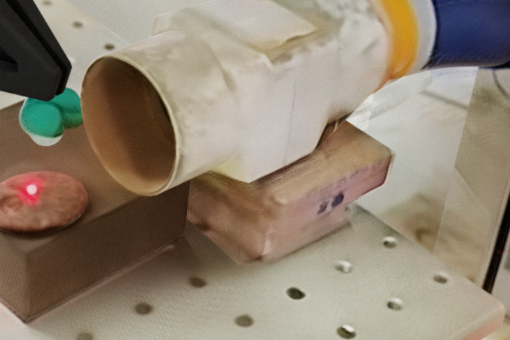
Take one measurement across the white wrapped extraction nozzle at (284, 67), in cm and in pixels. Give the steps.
Physical size ≈ 13.3 cm
Opposite edges: (89, 139), (415, 19)
Size in pixels = √((415 - 89)² + (139 - 19)²) = 347 px
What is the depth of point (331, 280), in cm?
46.1
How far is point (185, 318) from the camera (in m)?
0.44
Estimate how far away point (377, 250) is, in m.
0.48
